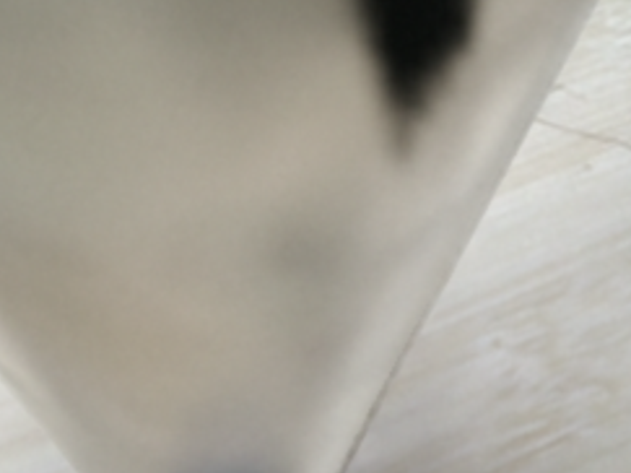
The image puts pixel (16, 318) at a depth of sixty-six millimetres.
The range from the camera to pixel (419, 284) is seventy millimetres.
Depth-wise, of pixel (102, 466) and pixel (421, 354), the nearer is pixel (102, 466).
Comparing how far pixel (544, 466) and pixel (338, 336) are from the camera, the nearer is pixel (338, 336).
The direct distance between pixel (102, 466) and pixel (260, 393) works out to fourteen millimetres.
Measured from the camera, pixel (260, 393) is seventy-two millimetres away.
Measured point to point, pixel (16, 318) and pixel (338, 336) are fourteen millimetres apart.
